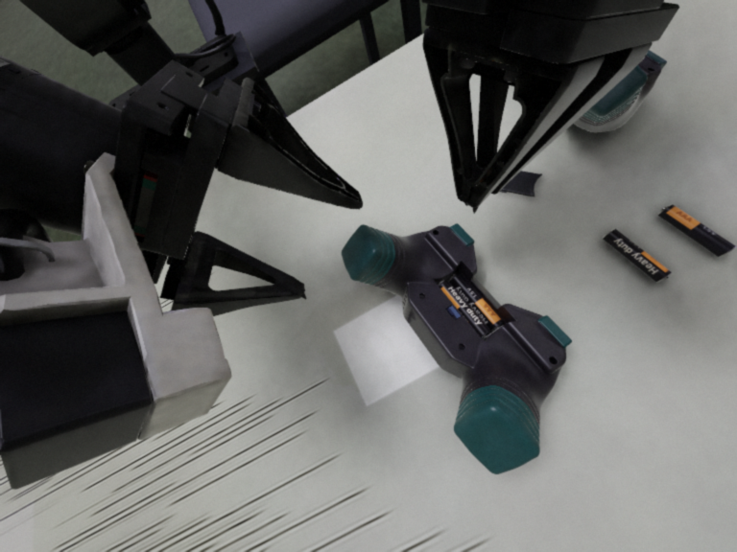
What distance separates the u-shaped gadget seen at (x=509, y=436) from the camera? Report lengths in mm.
roughly 135 mm
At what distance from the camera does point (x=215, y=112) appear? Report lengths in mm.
roughly 98 mm
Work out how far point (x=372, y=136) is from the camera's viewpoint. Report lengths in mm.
roughly 306 mm
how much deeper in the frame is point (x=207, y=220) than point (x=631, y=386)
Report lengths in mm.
roughly 140 mm
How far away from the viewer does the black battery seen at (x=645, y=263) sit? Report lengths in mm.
roughly 197 mm
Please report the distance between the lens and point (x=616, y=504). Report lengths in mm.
roughly 167 mm
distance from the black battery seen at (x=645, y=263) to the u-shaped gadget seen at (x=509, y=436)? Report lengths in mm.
roughly 159 mm
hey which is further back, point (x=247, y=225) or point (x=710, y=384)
point (x=247, y=225)
